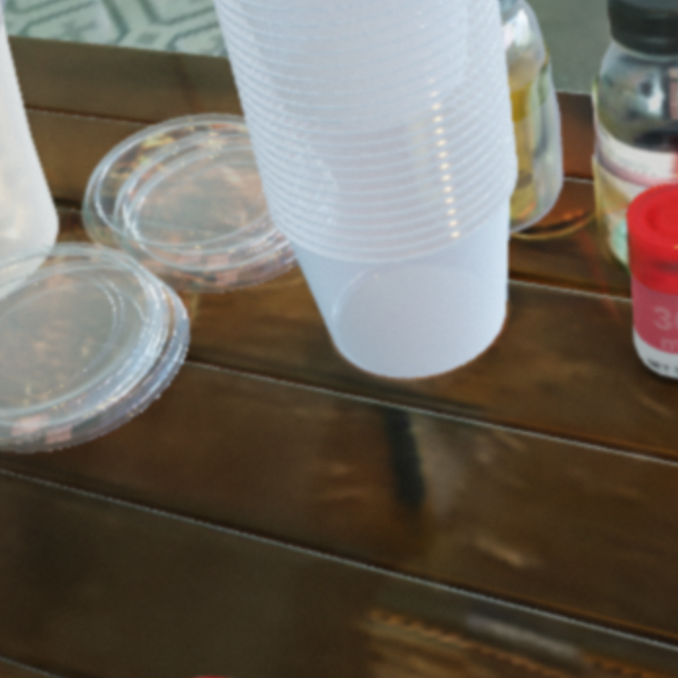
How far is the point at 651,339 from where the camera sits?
1.234ft

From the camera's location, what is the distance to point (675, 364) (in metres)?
0.38

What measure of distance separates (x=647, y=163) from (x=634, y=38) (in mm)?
35

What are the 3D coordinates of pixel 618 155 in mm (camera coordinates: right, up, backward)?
(73, 48, -384)

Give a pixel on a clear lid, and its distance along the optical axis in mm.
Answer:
(169, 192), 444 mm

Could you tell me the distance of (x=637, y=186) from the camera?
0.38 m

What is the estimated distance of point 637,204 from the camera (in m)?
0.36

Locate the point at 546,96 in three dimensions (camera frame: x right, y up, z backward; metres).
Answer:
(0.058, 0.068, -0.411)

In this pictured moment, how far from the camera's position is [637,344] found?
0.39 metres

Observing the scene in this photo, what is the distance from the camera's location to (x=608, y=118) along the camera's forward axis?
0.38m

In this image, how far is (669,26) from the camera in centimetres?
35.3

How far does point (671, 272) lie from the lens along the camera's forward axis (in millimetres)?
356

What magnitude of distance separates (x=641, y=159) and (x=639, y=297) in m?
0.04
